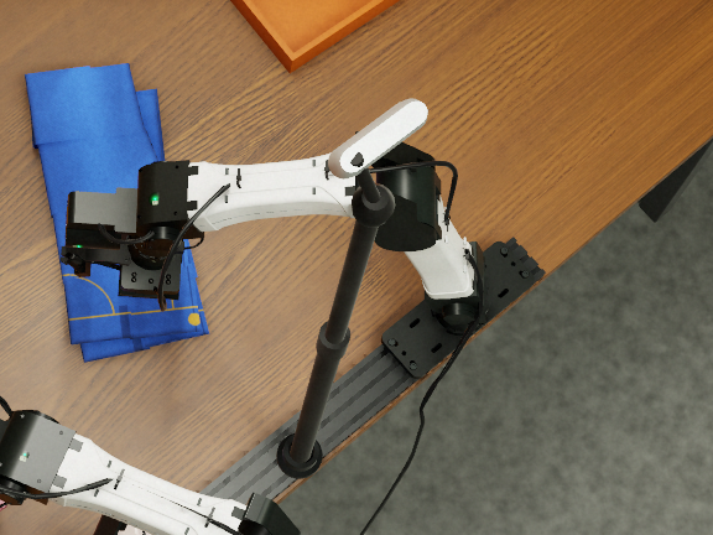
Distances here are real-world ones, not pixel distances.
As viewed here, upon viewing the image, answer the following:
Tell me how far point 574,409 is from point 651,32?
31.79 inches

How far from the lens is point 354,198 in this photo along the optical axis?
1.711 m

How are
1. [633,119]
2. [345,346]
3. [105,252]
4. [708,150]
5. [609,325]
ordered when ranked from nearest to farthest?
[345,346] < [105,252] < [633,119] < [708,150] < [609,325]

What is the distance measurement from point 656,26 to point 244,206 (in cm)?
81.6

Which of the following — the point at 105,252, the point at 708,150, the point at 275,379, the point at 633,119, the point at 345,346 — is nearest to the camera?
the point at 345,346

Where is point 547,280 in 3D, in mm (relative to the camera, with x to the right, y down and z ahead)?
(310, 21, 3425)

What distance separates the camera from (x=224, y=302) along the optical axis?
2566 mm

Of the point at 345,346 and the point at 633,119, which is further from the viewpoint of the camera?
the point at 633,119

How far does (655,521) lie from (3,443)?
60.56 inches

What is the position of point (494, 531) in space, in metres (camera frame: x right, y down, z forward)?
(0.214, 0.410, 3.279)

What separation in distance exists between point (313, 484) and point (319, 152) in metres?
0.790

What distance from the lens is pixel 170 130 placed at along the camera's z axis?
103.60 inches

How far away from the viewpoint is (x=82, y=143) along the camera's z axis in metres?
2.582

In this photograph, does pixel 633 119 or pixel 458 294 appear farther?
pixel 633 119

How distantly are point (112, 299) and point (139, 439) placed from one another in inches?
6.84

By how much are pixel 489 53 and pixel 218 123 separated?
363 millimetres

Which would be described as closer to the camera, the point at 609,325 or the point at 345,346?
the point at 345,346

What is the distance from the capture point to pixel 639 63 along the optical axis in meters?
2.735

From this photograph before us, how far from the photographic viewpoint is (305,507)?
325.9 centimetres

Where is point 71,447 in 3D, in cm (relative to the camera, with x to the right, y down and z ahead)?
(-27.2, 17.2, 202.1)

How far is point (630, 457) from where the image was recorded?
3.343 m

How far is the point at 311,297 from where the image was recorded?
8.467ft

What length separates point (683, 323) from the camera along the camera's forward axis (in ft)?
11.244
